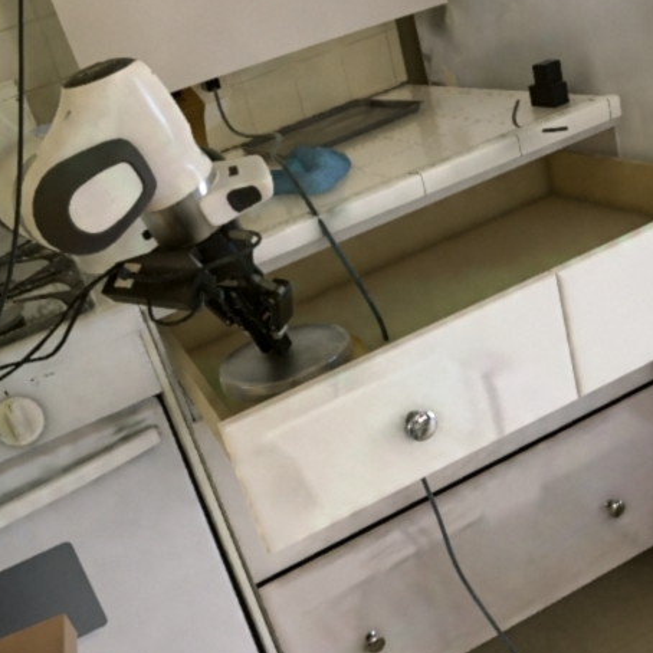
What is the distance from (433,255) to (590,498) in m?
0.498

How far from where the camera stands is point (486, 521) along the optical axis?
132.9 cm

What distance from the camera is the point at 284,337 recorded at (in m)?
0.883

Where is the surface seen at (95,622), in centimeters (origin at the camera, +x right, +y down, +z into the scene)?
(-29.9, 38.3, 104.1)

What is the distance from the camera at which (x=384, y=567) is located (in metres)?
1.274

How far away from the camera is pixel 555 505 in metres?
1.378

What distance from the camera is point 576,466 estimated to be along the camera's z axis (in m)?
1.370

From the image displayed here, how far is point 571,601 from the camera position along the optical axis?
1584mm

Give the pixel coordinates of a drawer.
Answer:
(590, 518)

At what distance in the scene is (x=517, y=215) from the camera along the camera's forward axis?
1359 mm

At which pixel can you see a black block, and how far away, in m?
(547, 71), 1.207 m

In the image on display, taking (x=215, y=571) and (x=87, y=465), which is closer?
(x=87, y=465)

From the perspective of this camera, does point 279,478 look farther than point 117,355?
No

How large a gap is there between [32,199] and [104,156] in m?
0.070

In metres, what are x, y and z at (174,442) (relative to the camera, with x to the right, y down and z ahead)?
(-0.192, 0.146, 1.016)

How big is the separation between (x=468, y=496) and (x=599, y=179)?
1.764 feet

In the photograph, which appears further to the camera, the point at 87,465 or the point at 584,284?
the point at 87,465

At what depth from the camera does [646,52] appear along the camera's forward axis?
112.7 centimetres

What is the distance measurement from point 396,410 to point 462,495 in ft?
1.747
